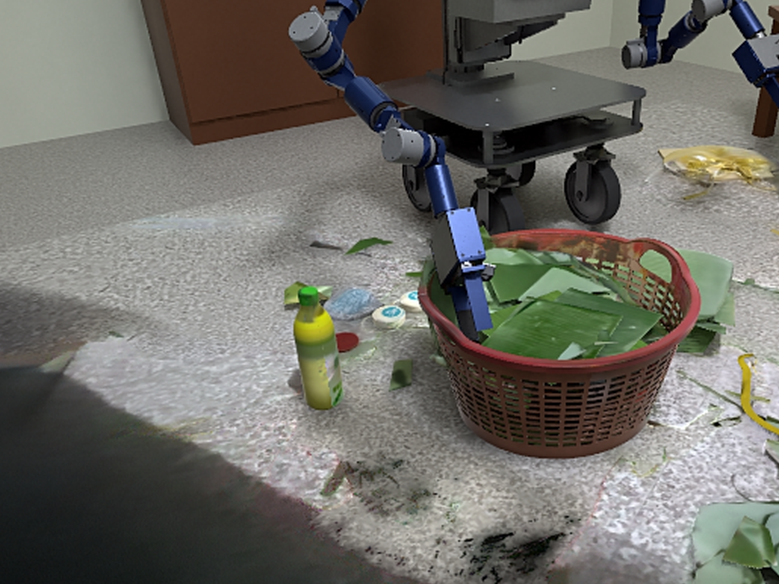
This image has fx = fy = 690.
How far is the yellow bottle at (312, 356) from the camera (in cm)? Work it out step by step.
Real size ≈ 6.9 cm
Edge pixels: (298, 359), (338, 353)
Apparent size = √((338 − 298)² + (359 − 353)²) = 40 px
Distance = focal length × real size / apparent size = 690 × 6.9 / 40 = 119.0 cm
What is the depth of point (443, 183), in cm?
111.4
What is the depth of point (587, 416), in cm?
104.5
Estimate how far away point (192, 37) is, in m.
2.47
